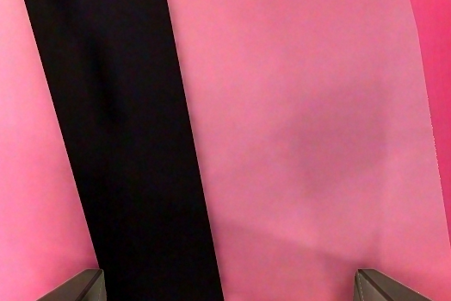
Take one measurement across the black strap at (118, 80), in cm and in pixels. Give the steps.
Real span: about 1.7 cm
Edges: (52, 99), (178, 64)
Span in pixels = sqrt((178 - 52)^2 + (99 - 64)^2) = 131 px
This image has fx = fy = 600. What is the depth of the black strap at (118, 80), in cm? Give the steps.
Distance = focal length * real span / span in pixels = 600 * 1.7 / 131 = 7.8 cm
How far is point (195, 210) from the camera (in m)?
0.082
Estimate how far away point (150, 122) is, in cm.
7.6
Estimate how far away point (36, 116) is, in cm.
7.8
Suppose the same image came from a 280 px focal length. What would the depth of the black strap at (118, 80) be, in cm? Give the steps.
Distance = focal length * real span / span in pixels = 280 * 1.7 / 131 = 3.6 cm
